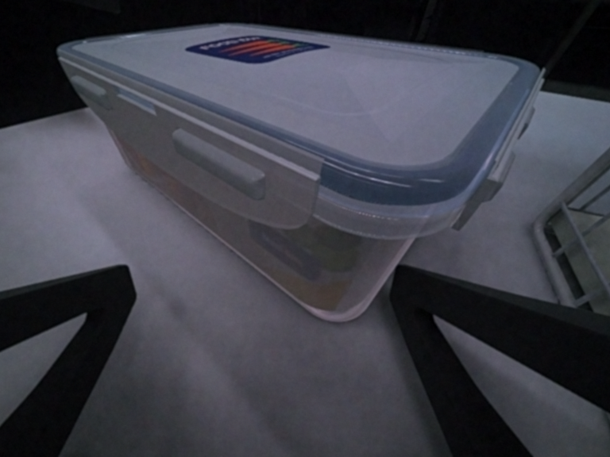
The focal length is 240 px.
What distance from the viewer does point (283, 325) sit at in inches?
3.54

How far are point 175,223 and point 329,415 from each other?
0.354 ft

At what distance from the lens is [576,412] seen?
0.274 ft

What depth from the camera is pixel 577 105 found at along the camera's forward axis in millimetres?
287

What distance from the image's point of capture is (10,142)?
162 millimetres

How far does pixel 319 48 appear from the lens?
0.11 meters

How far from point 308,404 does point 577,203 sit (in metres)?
0.19

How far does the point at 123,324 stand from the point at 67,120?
0.802 feet

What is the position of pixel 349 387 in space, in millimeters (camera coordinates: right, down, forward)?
(12, 51, 79)

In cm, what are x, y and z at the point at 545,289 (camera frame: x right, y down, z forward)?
(9.8, 2.6, 11.5)

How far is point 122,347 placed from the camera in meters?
0.08

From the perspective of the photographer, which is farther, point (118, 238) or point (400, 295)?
point (118, 238)

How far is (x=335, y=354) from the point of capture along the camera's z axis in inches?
3.36

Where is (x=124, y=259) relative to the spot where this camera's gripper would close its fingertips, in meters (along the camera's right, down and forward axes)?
(-0.070, -0.004, 0.020)

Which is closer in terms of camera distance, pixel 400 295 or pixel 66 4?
pixel 400 295

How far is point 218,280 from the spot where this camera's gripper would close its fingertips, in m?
0.03

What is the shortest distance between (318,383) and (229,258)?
0.203ft

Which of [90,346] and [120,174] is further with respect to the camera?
[120,174]

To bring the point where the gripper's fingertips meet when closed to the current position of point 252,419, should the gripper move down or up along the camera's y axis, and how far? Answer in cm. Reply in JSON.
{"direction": "down", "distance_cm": 3.9}

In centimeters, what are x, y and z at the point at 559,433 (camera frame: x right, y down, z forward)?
(7.1, 5.9, 7.9)

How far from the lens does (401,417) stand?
7.6 centimetres

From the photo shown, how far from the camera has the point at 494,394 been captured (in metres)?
0.08

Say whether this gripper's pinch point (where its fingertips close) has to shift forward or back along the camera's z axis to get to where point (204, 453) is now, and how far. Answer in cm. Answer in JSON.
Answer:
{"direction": "back", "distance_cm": 1.9}

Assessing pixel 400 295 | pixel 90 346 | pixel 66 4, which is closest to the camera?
pixel 90 346

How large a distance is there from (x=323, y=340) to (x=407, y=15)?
1626mm

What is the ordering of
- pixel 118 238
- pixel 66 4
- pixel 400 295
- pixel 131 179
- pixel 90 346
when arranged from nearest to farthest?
pixel 90 346
pixel 400 295
pixel 118 238
pixel 131 179
pixel 66 4

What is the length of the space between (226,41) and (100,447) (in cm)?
16.0
